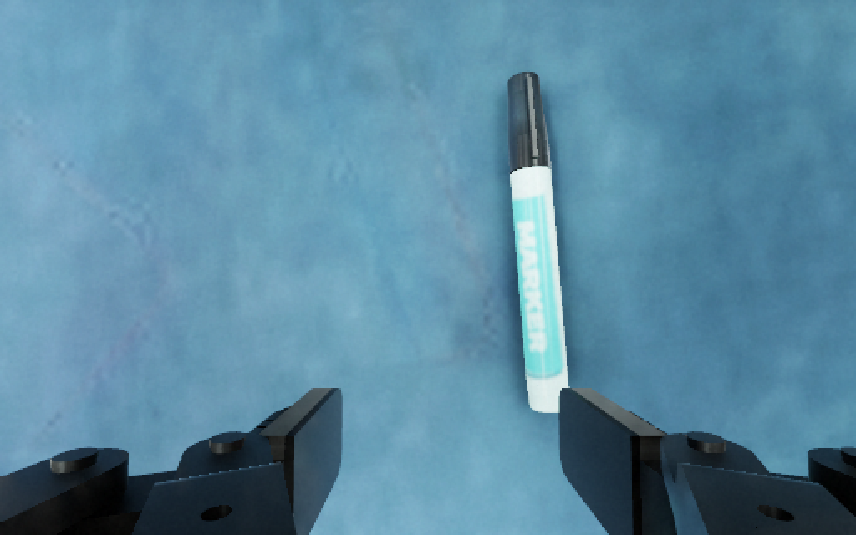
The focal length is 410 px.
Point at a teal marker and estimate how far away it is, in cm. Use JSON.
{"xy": [544, 308], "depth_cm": 16.6}
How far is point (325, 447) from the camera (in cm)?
9.0
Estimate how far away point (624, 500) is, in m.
0.07
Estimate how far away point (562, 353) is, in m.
0.17
